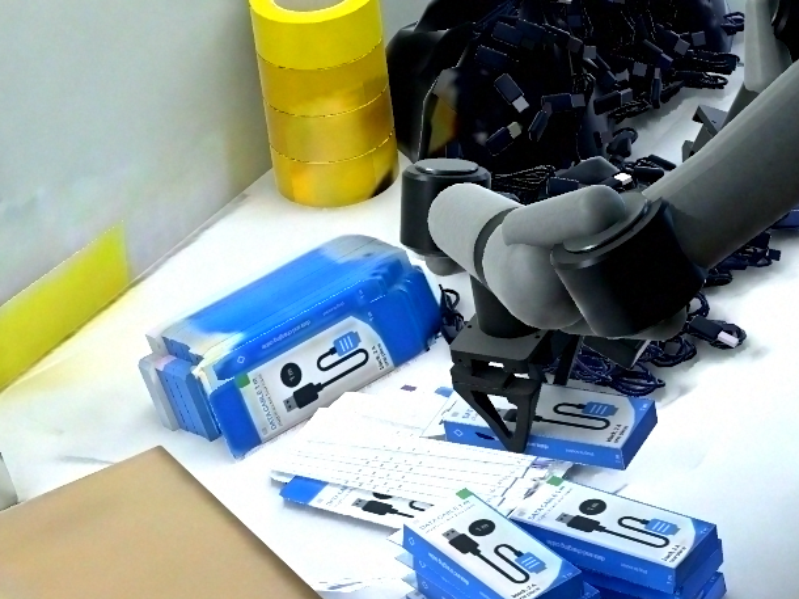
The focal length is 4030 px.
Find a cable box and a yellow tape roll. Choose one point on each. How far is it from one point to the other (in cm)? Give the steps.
Cable box: at (561, 514), depth ≈ 315.3 cm
Yellow tape roll: at (345, 180), depth ≈ 374.5 cm
Offset in the image plane ≈ 34.8 cm
Depth offset = 374.5 - 315.3 = 59.2 cm
Total distance = √(offset in the image plane² + depth offset²) = √(34.8² + 59.2²) = 68.7 cm
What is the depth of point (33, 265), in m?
3.562
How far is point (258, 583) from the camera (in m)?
3.036
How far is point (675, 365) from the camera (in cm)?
346.8
